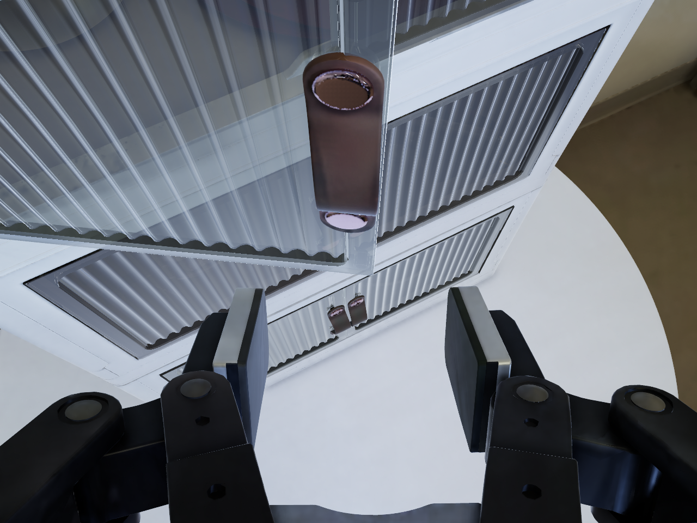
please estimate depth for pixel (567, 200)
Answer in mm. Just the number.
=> 945
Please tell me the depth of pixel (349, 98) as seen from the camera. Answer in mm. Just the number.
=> 159
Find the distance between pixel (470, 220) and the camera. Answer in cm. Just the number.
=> 64.0
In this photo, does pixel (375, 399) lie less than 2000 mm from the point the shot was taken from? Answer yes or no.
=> Yes.
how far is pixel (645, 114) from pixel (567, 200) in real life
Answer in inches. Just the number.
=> 43.4
